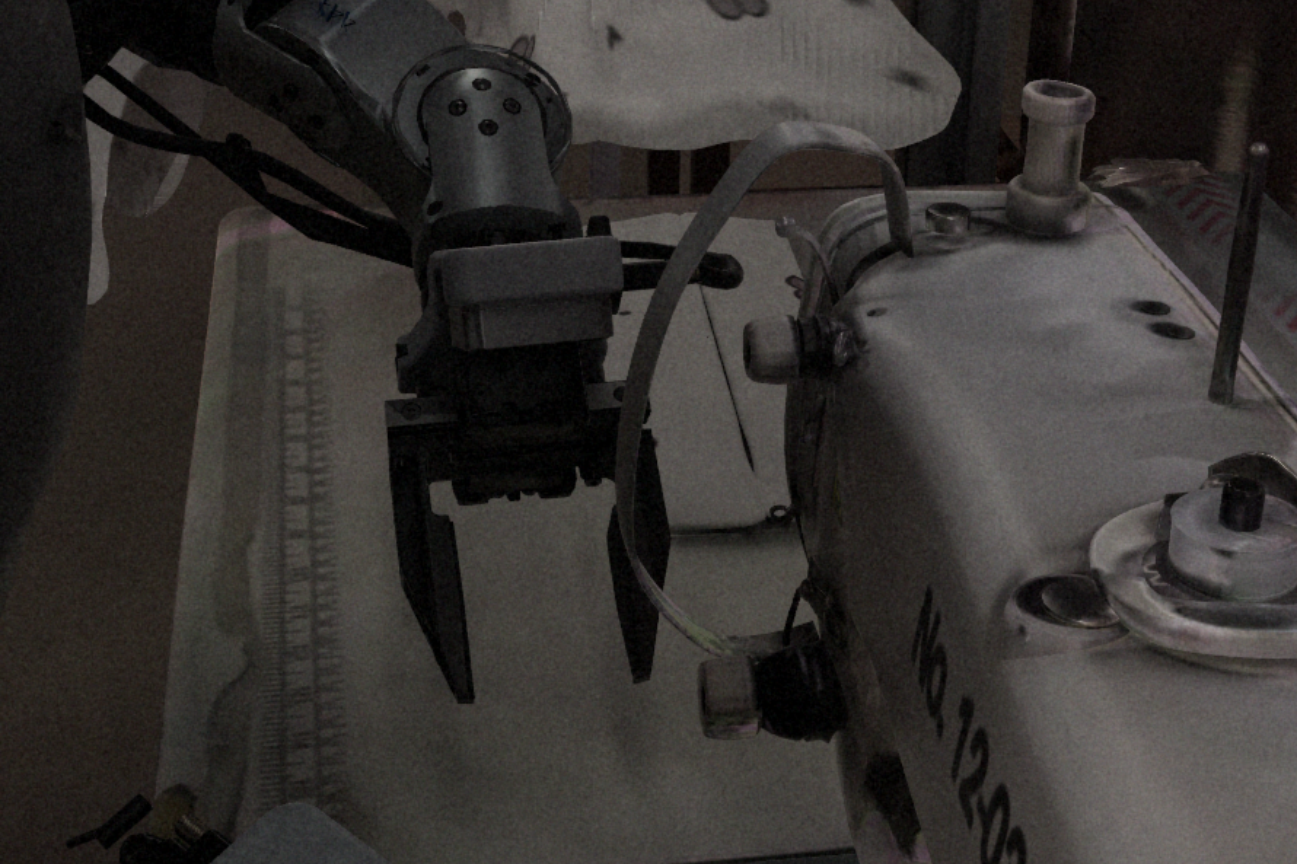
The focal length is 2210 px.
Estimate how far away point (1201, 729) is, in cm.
31.7
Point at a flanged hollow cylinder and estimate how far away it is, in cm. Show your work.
Position in the image: (1066, 112)
Edge pixels: (1045, 232), (1062, 81)
Size in pixels = √((1062 - 1045)² + (232 - 81)²) = 152 px
Real size ≈ 3.3 cm
Depth = focal length · real size / size in pixels = 2210 · 3.3 / 152 = 48.0 cm
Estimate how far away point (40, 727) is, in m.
2.06
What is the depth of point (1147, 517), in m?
0.37
